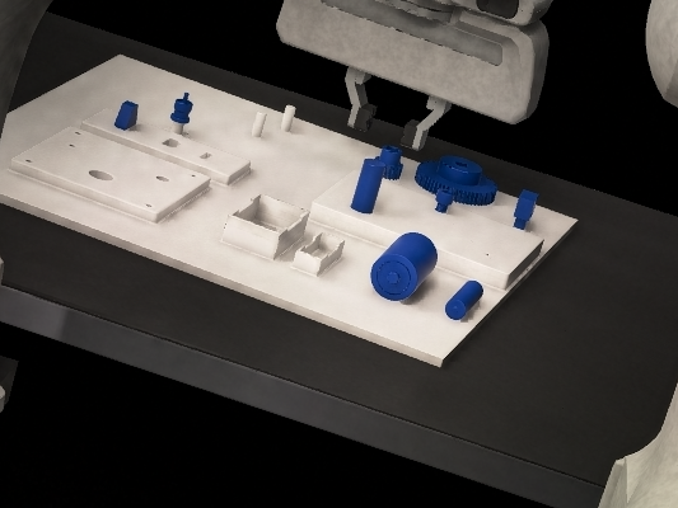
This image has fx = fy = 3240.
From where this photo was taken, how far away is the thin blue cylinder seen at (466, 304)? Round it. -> That's 7 feet.
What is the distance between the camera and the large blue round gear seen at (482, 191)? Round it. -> Roughly 8 feet.
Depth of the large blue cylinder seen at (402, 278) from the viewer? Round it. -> The large blue cylinder seen at (402, 278) sits about 7 feet away.
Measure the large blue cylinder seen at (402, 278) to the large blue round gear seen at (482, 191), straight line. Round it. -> Best guess: 1 foot.
